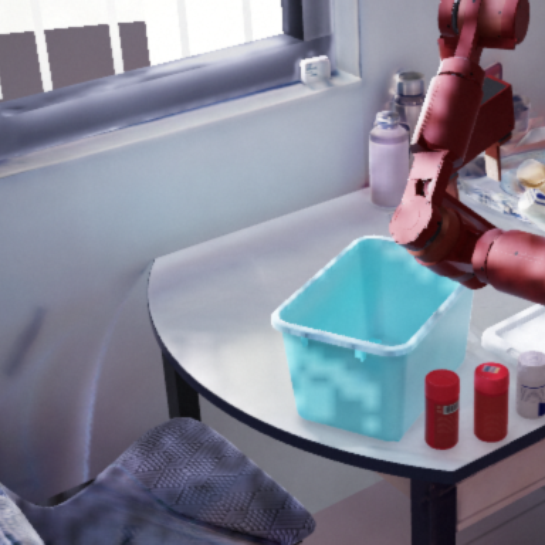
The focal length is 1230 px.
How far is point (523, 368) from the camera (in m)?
1.73
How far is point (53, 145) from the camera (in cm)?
215.5
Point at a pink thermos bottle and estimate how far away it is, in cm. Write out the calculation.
Pixel: (393, 159)
Edge pixels: (388, 110), (388, 208)
Apparent size = 208 − 110 = 98 px
Real size ≈ 19.3 cm
Depth = focal length × real size ÷ apparent size = 1230 × 19.3 ÷ 98 = 242.2 cm
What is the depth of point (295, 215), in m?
2.42
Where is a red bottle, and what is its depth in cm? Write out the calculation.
Pixel: (491, 429)
Edge pixels: (474, 415), (507, 415)
Apparent size = 507 − 474 = 33 px
Real size ≈ 4.6 cm
Depth = focal length × real size ÷ apparent size = 1230 × 4.6 ÷ 33 = 171.5 cm
